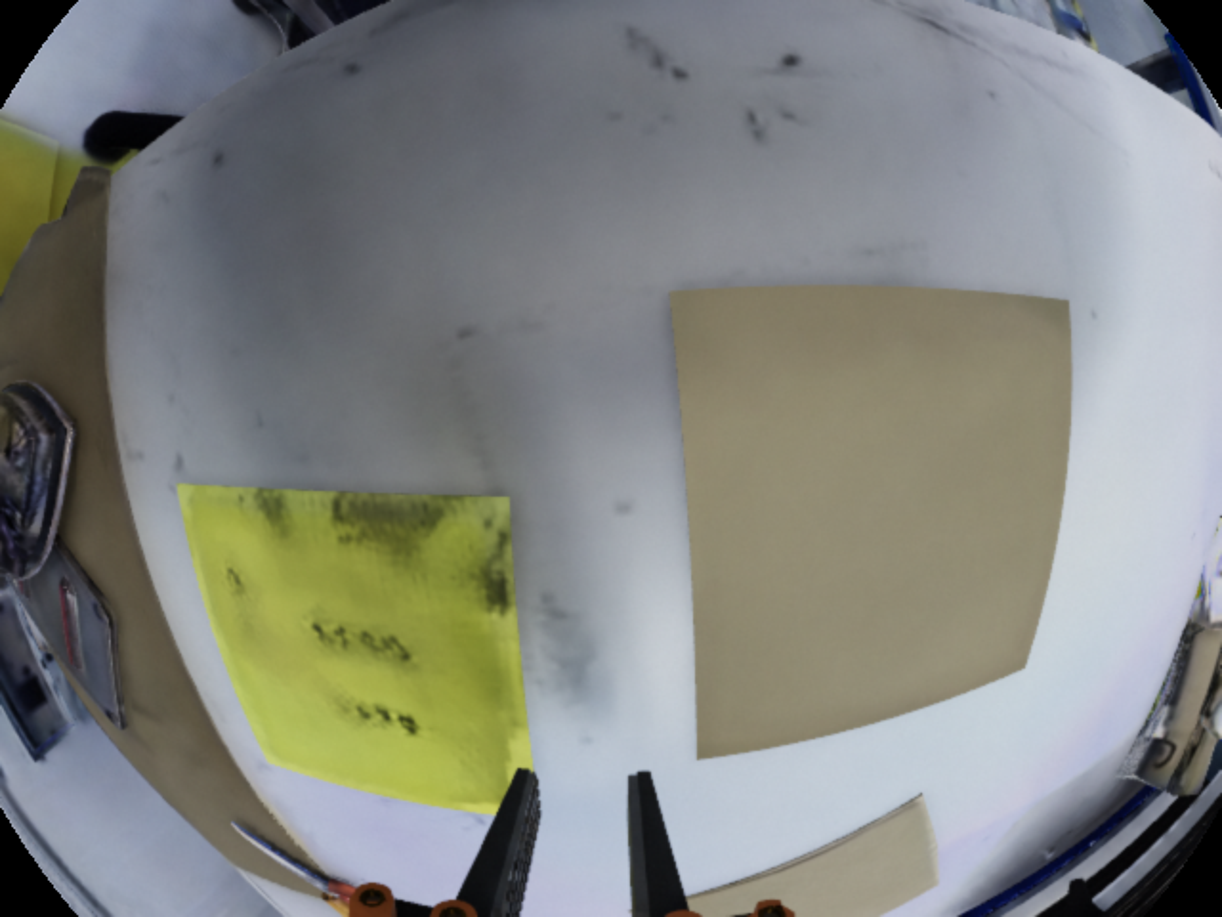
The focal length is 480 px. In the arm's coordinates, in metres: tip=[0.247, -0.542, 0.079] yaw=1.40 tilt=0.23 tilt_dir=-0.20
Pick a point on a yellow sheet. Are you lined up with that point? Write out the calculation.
Yellow sheet: pixel (398, 606)
Going straight down, the gripper lands at: (589, 711)
Offset right in the image ≈ -0.074 m
Offset up in the image ≈ 0.048 m
Image right, in the arm's axes = (cos(yaw), sin(yaw)) = (cos(1.40), sin(1.40)) = (0.170, 0.985)
Image up, in the arm's axes = (-sin(yaw), cos(yaw)) = (-0.985, 0.170)
Move = offset right · image right + offset up · image up = -0.074 · (0.170, 0.985) + 0.048 · (-0.985, 0.170) = (-0.060, -0.065) m
Target = tip + move = (0.247, -0.542) + (-0.060, -0.065) = (0.187, -0.607) m
Distance to move = √((-0.060)² + (-0.065)²) = 0.088 m
Lined up (within 0.02 m)? 0.088 ≥ 0.02, so no
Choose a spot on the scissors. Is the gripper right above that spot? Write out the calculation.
Scissors: pixel (335, 887)
Going straight down, the gripper lands at: (589, 711)
Offset right in the image ≈ -0.197 m
Offset up in the image ≈ -0.217 m
Image right, in the arm's axes = (cos(yaw), sin(yaw)) = (cos(1.40), sin(1.40)) = (0.170, 0.985)
Image up, in the arm's axes = (-sin(yaw), cos(yaw)) = (-0.985, 0.170)
Move = offset right · image right + offset up · image up = -0.197 · (0.170, 0.985) + (-0.217) · (-0.985, 0.170) = (0.180, -0.231) m
Target = tip + move = (0.247, -0.542) + (0.180, -0.231) = (0.427, -0.773) m
Distance to move = √(0.180² + (-0.231)²) = 0.293 m
Lined up (within 0.02 m)? 0.293 ≥ 0.02, so no
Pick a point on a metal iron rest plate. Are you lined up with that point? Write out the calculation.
Metal iron rest plate: pixel (96, 625)
Going straight down, the gripper lands at: (589, 711)
Offset right in the image ≈ -0.342 m
Offset up in the image ≈ -0.008 m, ignoring height (the point only appears above the landing spot because of the viewpoint)
Image right, in the arm's axes = (cos(yaw), sin(yaw)) = (cos(1.40), sin(1.40)) = (0.170, 0.985)
Image up, in the arm's axes = (-sin(yaw), cos(yaw)) = (-0.985, 0.170)
Move = offset right · image right + offset up · image up = -0.342 · (0.170, 0.985) + (-0.008) · (-0.985, 0.170) = (-0.050, -0.338) m
Target = tip + move = (0.247, -0.542) + (-0.050, -0.338) = (0.197, -0.880) m
Distance to move = √((-0.050)² + (-0.338)²) = 0.342 m
Lined up (within 0.02 m)? 0.342 ≥ 0.02, so no
